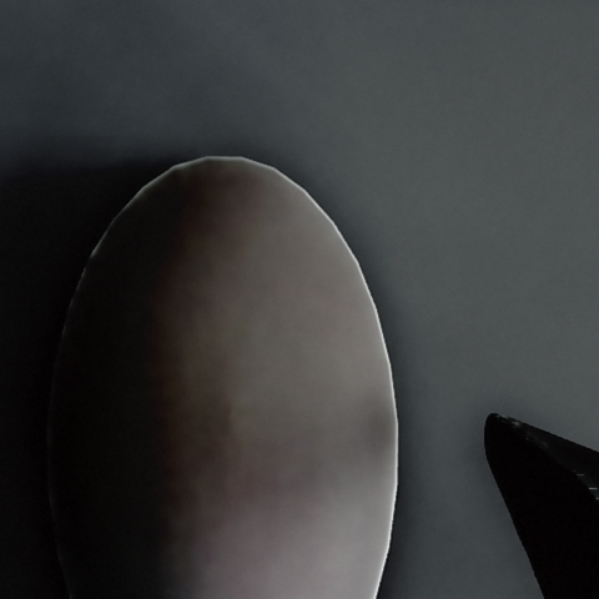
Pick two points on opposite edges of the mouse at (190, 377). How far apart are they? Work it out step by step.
Real size: about 5.4 cm
Edges: (52, 377), (391, 377)
Apparent size = 391 - 52 = 339 px
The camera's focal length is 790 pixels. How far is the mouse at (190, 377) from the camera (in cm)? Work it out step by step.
Depth = focal length * real size / apparent size = 790 * 5.4 / 339 = 12.6 cm
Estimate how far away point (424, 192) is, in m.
0.16
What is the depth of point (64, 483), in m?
0.12
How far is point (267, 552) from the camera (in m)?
0.11
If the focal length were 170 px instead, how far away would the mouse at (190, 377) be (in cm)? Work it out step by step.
Depth = focal length * real size / apparent size = 170 * 5.4 / 339 = 2.7 cm
